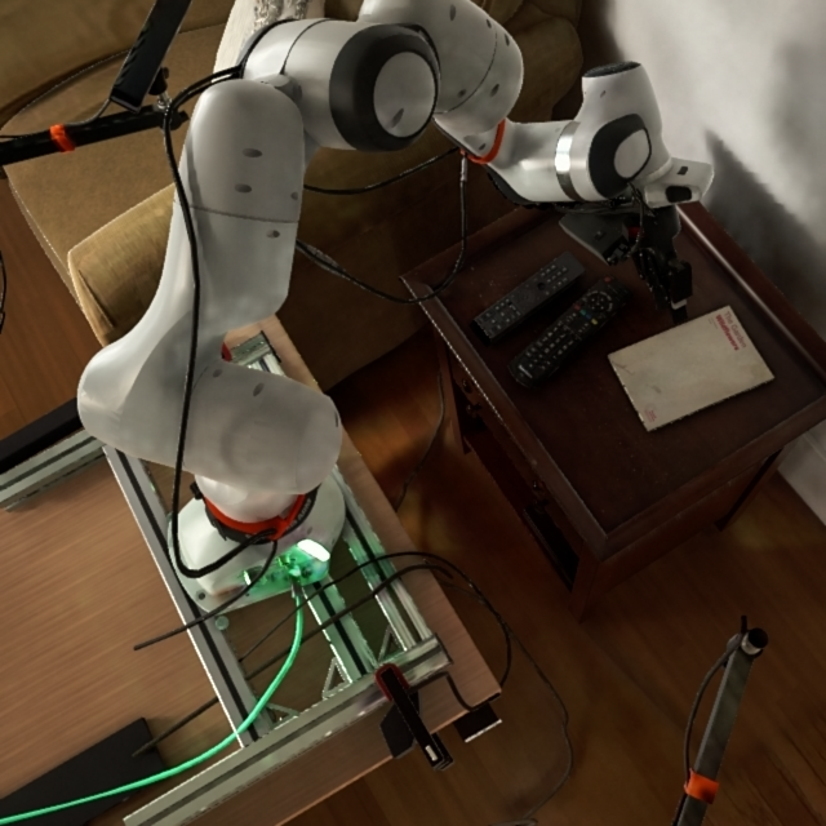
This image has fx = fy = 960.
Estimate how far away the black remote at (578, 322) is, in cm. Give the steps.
Actual span ≈ 21.1 cm
Endpoints: (517, 381), (621, 282)
Span in the image = √((621 − 517)² + (381 − 282)²) = 144 px
Depth = focal length × actual span / span in the image = 960 × 21.1 / 144 = 140.7 cm
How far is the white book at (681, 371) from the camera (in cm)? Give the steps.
Actual span ≈ 18.9 cm
Endpoints: (627, 394), (751, 342)
Span in the image = √((751 − 627)² + (394 − 342)²) = 134 px
Depth = focal length × actual span / span in the image = 960 × 18.9 / 134 = 135.4 cm
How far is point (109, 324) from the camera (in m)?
1.416
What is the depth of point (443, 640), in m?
1.180
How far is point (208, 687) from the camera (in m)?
1.187
